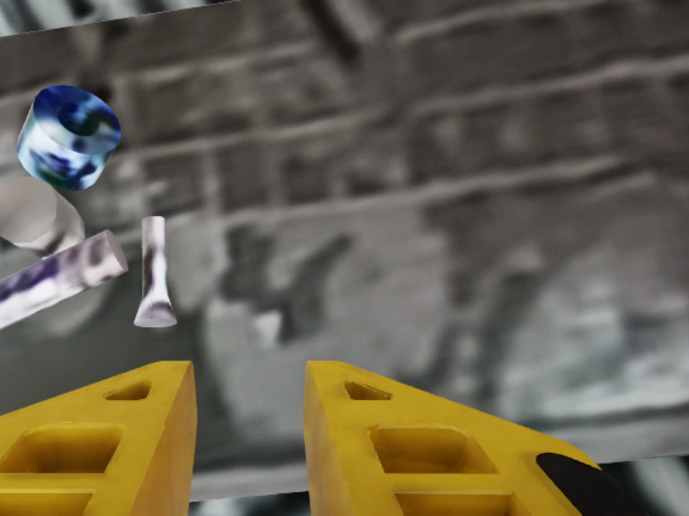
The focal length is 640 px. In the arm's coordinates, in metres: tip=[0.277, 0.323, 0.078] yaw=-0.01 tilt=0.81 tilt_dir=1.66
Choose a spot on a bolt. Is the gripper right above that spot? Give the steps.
Bolt: pixel (152, 239)
Going straight down, the gripper lands at: (270, 390)
Error right in the image ≈ -0.023 m
Error up in the image ≈ 0.030 m
Image right, in the arm's axes = (cos(yaw), sin(yaw)) = (cos(-0.01), sin(-0.01)) = (1.000, -0.010)
Image up, in the arm's axes = (-sin(yaw), cos(yaw)) = (0.010, 1.000)
Move = error right * image right + error up * image up = -0.023 * (1.000, -0.010) + 0.030 * (0.010, 1.000) = (-0.023, 0.030) m
Target = tip + move = (0.277, 0.323) + (-0.023, 0.030) = (0.254, 0.353) m
Distance to move = sqrt((-0.023)^2 + 0.030^2) = 0.038 m
Lined up (within 0.02 m)? 0.038 >= 0.02, so no
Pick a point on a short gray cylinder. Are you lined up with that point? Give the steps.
Short gray cylinder: pixel (50, 233)
Going straight down, the gripper lands at: (270, 390)
Error right in the image ≈ -0.041 m
Error up in the image ≈ 0.030 m
Image right, in the arm's axes = (cos(yaw), sin(yaw)) = (cos(-0.01), sin(-0.01)) = (1.000, -0.010)
Image up, in the arm's axes = (-sin(yaw), cos(yaw)) = (0.010, 1.000)
Move = error right * image right + error up * image up = -0.041 * (1.000, -0.010) + 0.030 * (0.010, 1.000) = (-0.041, 0.030) m
Target = tip + move = (0.277, 0.323) + (-0.041, 0.030) = (0.236, 0.353) m
Distance to move = sqrt((-0.041)^2 + 0.030^2) = 0.051 m
Lined up (within 0.02 m)? 0.051 >= 0.02, so no
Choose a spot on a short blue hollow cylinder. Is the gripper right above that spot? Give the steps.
Short blue hollow cylinder: pixel (52, 130)
Going straight down, the gripper lands at: (270, 390)
Error right in the image ≈ -0.039 m
Error up in the image ≈ 0.049 m
Image right, in the arm's axes = (cos(yaw), sin(yaw)) = (cos(-0.01), sin(-0.01)) = (1.000, -0.010)
Image up, in the arm's axes = (-sin(yaw), cos(yaw)) = (0.010, 1.000)
Move = error right * image right + error up * image up = -0.039 * (1.000, -0.010) + 0.049 * (0.010, 1.000) = (-0.039, 0.049) m
Target = tip + move = (0.277, 0.323) + (-0.039, 0.049) = (0.238, 0.372) m
Distance to move = sqrt((-0.039)^2 + 0.049^2) = 0.063 m
Lined up (within 0.02 m)? 0.063 >= 0.02, so no
